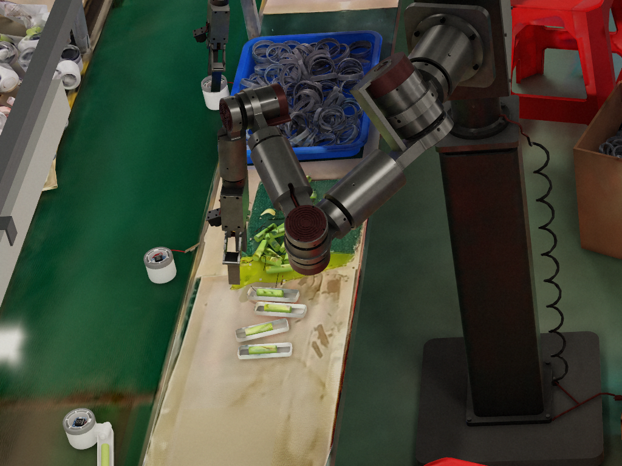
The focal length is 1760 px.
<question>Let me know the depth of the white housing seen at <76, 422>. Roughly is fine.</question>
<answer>319 cm</answer>
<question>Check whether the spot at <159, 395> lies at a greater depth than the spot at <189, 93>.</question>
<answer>Nope</answer>
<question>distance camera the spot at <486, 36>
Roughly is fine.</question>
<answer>321 cm</answer>
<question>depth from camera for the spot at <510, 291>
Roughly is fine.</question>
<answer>379 cm</answer>
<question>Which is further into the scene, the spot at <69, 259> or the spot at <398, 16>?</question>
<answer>The spot at <398, 16></answer>
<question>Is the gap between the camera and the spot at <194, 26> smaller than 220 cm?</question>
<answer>Nope</answer>
